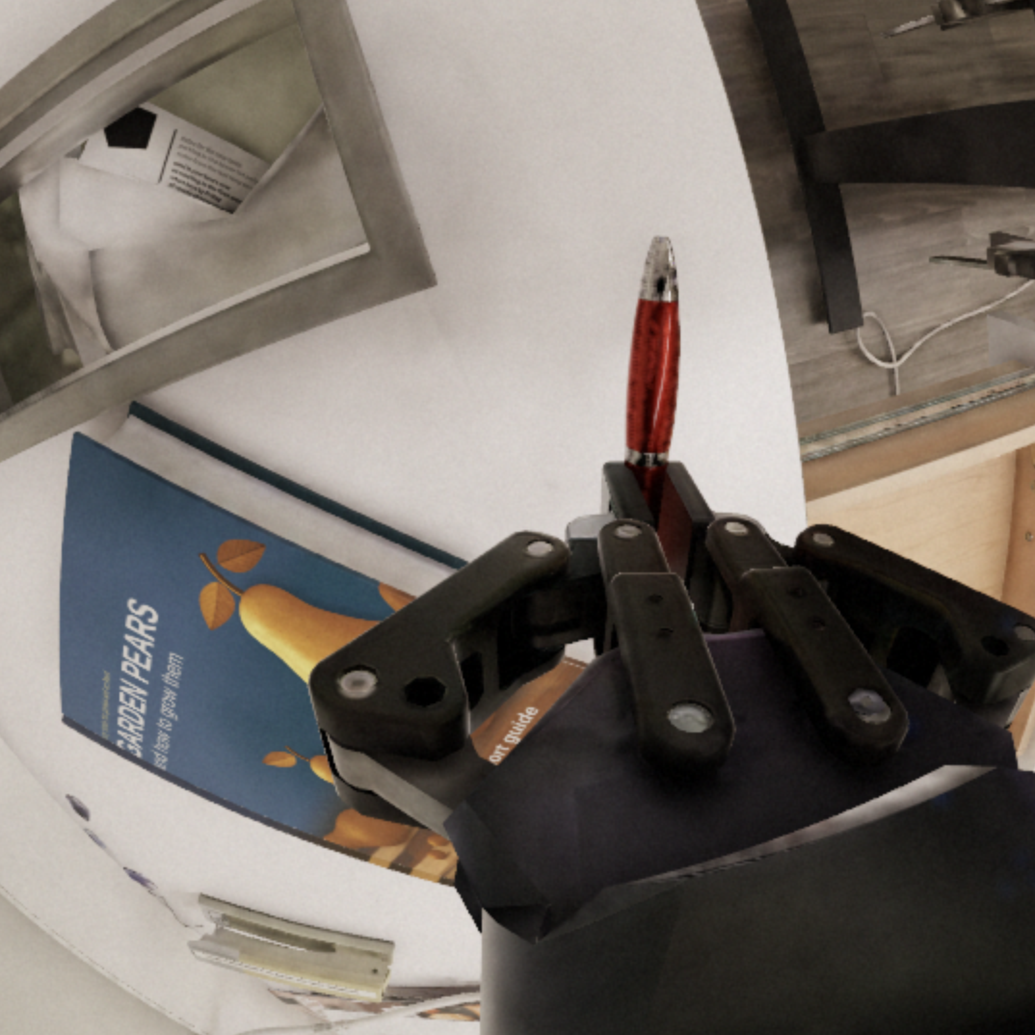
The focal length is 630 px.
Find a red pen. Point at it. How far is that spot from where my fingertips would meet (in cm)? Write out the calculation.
Where the fingertips would meet: pixel (639, 493), depth ~ 17.0 cm
Red pen: pixel (648, 438), depth ~ 15.3 cm
Forward = object depth - fingertip depth = 15.3 - 17.0 = -1.7 cm
Right of the fingertips ~ -0.1 cm
Down from the fingertips ~ -1.5 cm
Distance = sqrt(forward**2 + right**2 + down**2) = sqrt((-1.7)**2 + (-0.1)**2 + (-1.5)**2) = 2.3 cm
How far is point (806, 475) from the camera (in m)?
0.35
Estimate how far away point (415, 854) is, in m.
0.28
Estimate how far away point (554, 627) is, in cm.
11.9
